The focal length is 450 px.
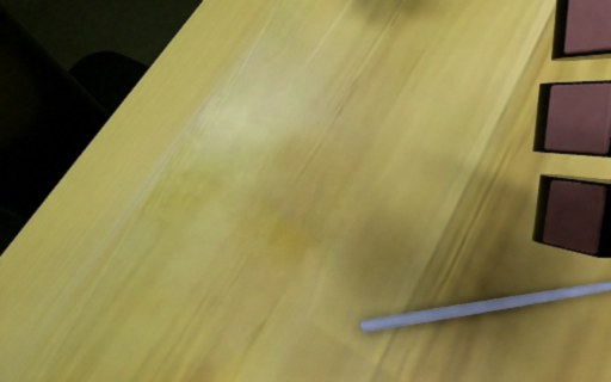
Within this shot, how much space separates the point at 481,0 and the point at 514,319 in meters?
0.29

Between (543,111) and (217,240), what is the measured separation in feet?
0.86

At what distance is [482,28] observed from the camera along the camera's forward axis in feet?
1.35

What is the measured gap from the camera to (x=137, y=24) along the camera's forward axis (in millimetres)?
1508

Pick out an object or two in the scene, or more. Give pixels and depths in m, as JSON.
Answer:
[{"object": "periwinkle chopstick", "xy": [369, 324], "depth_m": 0.317}]

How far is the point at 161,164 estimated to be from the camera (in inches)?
15.74

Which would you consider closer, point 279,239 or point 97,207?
point 279,239

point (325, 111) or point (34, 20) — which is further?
point (34, 20)

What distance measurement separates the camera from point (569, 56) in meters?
0.16

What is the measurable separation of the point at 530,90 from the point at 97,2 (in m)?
1.61

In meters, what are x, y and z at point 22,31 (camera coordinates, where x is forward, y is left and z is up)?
(0.412, 0.261, 0.147)

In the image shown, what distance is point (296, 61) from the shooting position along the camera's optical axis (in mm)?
425

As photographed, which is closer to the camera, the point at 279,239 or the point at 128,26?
the point at 279,239

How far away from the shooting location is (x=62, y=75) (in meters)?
0.46

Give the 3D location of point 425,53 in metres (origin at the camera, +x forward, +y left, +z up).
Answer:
(0.410, -0.110, 0.126)

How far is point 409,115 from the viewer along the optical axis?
15.22 inches

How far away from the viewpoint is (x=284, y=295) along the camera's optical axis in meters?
0.34

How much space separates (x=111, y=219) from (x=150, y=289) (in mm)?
75
